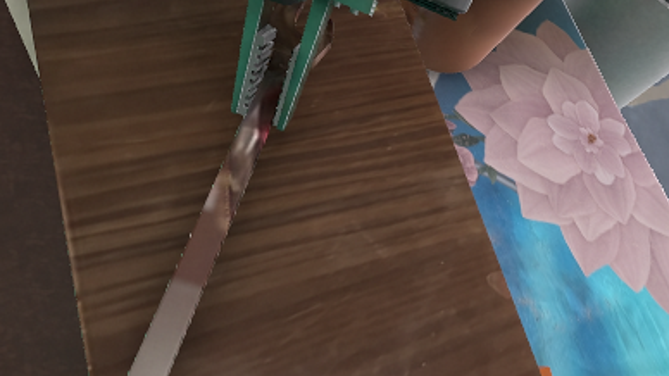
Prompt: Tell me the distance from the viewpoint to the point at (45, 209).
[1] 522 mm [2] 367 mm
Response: 2

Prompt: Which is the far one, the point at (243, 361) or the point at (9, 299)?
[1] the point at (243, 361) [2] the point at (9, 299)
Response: 2

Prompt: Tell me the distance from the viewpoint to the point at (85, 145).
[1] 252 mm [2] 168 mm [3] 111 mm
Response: 1

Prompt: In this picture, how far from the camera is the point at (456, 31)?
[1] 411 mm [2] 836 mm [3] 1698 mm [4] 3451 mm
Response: 1

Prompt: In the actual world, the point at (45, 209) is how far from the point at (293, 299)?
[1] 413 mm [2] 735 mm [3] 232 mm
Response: 3

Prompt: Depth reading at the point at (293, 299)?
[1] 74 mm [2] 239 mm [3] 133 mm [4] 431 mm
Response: 2

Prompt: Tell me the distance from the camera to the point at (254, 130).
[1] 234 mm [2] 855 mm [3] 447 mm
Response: 1

